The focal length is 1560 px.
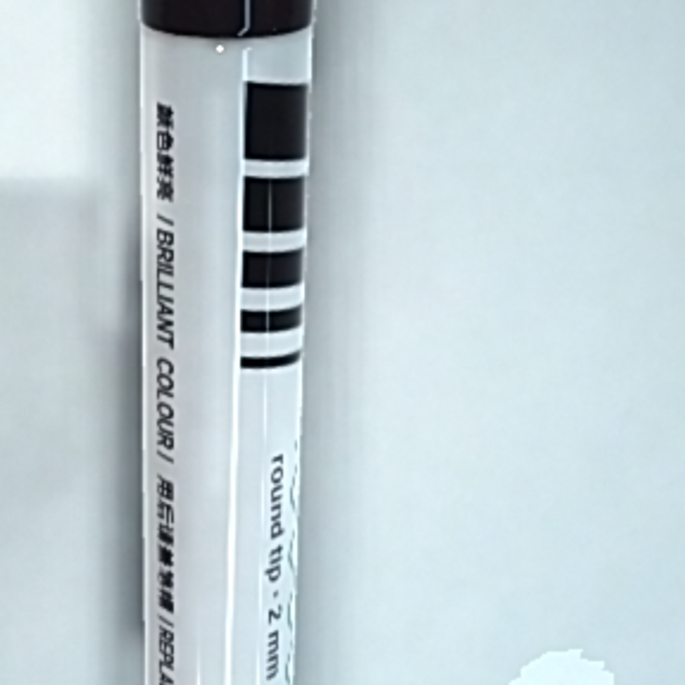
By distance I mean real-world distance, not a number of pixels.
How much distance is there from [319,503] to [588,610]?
0.031 metres

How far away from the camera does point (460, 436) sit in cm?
15.9

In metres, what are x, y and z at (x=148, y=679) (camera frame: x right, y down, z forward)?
(-0.019, 0.034, 0.154)

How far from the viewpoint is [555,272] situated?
153 millimetres

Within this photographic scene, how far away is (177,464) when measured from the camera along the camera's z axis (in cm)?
14.2

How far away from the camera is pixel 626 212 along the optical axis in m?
0.151

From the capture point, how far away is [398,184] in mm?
148

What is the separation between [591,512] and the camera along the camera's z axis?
16.3cm

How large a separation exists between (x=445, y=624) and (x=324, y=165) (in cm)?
5.2

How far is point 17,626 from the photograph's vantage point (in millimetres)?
163

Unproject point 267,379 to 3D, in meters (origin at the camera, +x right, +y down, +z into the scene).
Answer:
(-0.007, 0.003, 0.139)

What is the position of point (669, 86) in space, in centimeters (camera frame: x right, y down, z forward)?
(3.0, -2.3, 14.7)

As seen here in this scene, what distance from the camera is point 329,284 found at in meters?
0.152

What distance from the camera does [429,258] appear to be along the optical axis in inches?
5.96
